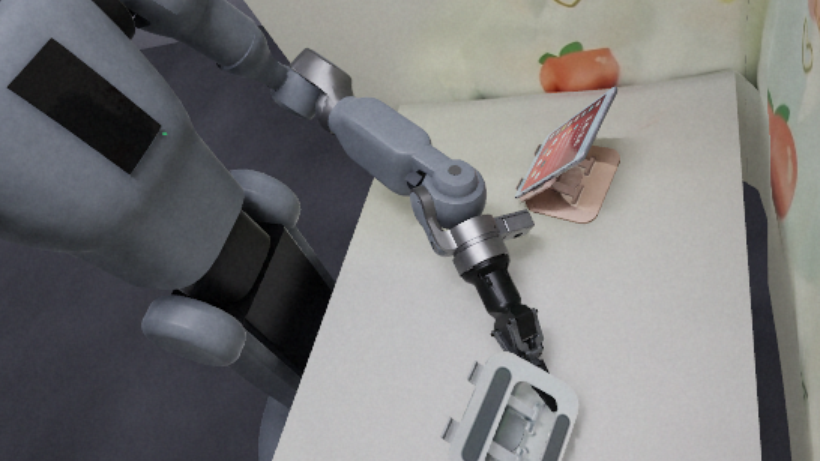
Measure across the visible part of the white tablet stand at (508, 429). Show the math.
Real size ≈ 11.6 cm
Edge pixels: (465, 410), (562, 454)
Size in pixels = √((562 − 465)² + (454 − 410)²) = 107 px
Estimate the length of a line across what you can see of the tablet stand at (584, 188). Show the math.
Real size ≈ 13.7 cm
Edge pixels: (547, 216), (618, 164)
Size in pixels = √((618 − 547)² + (216 − 164)²) = 88 px
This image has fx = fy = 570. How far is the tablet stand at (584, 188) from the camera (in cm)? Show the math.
Distance = focal length × real size ÷ size in pixels = 570 × 13.7 ÷ 88 = 88.7 cm
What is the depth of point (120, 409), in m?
1.974
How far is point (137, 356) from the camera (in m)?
2.100
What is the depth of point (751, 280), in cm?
140.9
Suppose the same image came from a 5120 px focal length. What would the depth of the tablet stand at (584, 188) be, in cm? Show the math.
Distance = focal length × real size ÷ size in pixels = 5120 × 13.7 ÷ 88 = 797.1 cm
